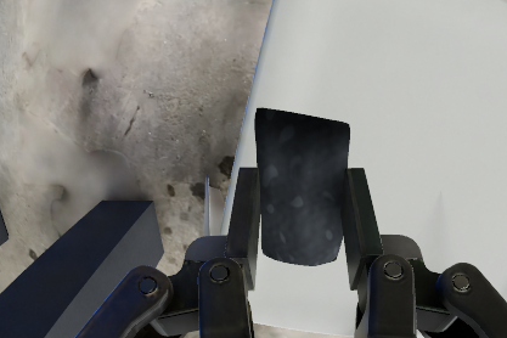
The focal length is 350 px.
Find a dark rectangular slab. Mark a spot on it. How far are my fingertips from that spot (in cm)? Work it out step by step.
Where the fingertips would meet: pixel (301, 186), depth ~ 12.6 cm
Dark rectangular slab: pixel (293, 235), depth ~ 12.9 cm
Forward = object depth - fingertip depth = 12.9 - 12.6 = 0.3 cm
Right of the fingertips ~ -0.3 cm
Down from the fingertips ~ 2.0 cm
Straight-line distance = sqrt(forward**2 + right**2 + down**2) = sqrt(0.3**2 + (-0.3)**2 + 2.0**2) = 2.0 cm
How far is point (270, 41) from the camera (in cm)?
23.0
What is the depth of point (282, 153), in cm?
12.1
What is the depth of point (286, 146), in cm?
12.0
